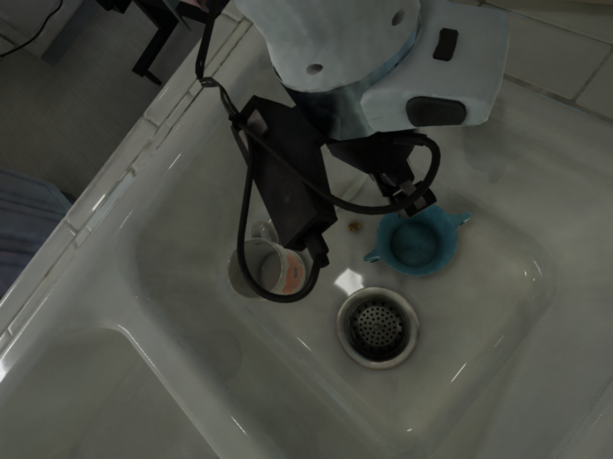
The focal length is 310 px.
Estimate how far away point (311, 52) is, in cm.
15.4
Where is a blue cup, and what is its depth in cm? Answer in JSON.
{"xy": [406, 239], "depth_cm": 44.5}
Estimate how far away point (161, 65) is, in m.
1.710
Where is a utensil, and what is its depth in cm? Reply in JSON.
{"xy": [354, 190], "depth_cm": 49.6}
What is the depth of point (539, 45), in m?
0.263
